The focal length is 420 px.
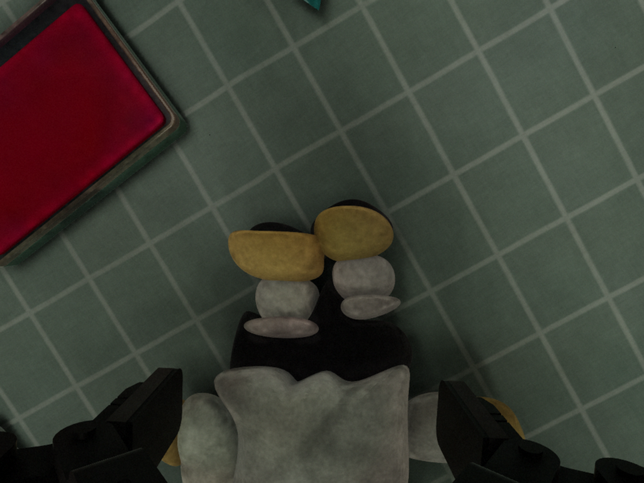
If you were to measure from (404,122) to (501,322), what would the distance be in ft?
0.373

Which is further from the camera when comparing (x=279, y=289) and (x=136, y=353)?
(x=136, y=353)

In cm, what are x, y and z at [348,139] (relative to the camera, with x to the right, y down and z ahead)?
(1.3, -5.1, 21.1)

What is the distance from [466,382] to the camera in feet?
0.724

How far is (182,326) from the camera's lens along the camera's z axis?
22.3 cm

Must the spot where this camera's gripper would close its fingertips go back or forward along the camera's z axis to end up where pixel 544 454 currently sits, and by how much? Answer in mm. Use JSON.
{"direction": "back", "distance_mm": 51}

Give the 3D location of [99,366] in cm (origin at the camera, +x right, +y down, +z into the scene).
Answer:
(-12.0, 6.8, 22.7)

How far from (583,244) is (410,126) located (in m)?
0.106

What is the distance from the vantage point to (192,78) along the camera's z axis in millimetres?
211

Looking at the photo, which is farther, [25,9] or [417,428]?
[25,9]

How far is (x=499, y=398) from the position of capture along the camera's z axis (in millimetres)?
221

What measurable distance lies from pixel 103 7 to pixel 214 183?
10.2cm

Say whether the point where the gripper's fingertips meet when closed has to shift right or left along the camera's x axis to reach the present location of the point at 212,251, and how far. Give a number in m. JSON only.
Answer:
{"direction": "left", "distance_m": 0.053}

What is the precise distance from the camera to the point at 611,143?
0.207 metres

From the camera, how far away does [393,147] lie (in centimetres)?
21.1

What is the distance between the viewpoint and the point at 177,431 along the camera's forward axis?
0.447 feet

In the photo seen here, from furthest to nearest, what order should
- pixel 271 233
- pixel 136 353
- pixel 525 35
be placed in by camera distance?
pixel 136 353 → pixel 525 35 → pixel 271 233

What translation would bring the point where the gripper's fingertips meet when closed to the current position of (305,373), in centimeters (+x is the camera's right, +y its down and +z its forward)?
(-0.3, 0.5, 3.8)

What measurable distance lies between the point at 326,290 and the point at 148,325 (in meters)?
0.105

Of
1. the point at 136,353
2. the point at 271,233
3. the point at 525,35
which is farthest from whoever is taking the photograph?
the point at 136,353

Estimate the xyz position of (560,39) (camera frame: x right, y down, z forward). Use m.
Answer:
(0.115, -0.098, 0.203)

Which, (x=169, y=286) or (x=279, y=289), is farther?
(x=169, y=286)

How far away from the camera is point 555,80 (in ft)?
0.672

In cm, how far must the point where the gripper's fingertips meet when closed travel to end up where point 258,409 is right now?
2.4

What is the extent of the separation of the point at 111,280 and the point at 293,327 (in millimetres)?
112

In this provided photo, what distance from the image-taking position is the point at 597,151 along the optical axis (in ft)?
0.681

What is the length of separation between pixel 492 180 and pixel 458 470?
0.140 m
